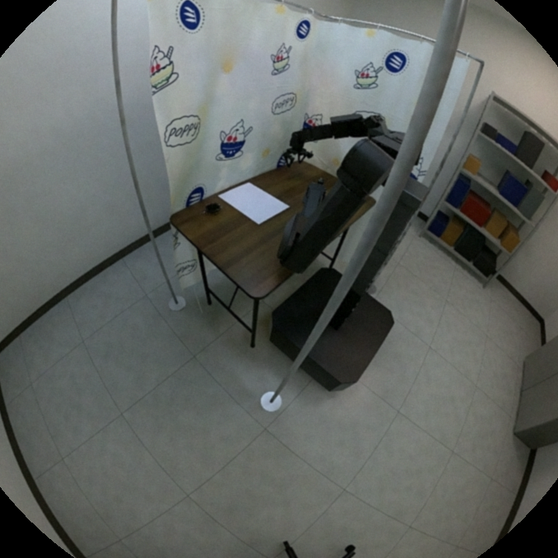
How far back from the lens is the spot at x=172, y=426 in feet?
3.5

Give the depth of the spot at x=371, y=389 relative to the camera. Answer in feet.
4.4

How far apart, point to point, are the spot at x=323, y=388 and the spot at x=104, y=301 in feet?
5.4

Checking: how far is the spot at x=323, y=388 from my camera right now in feet?
4.4

The spot at x=104, y=301 — depth in feet?
4.8

If I'm looking through this camera, how far away is the spot at x=85, y=323 in feet?
4.3

Estimate how far from the lens the spot at x=142, y=137 is. Answer in feet.
4.1

the camera and the spot at x=34, y=260 more than 2.5 ft apart? Write 1 for yes and 0 for no.
1

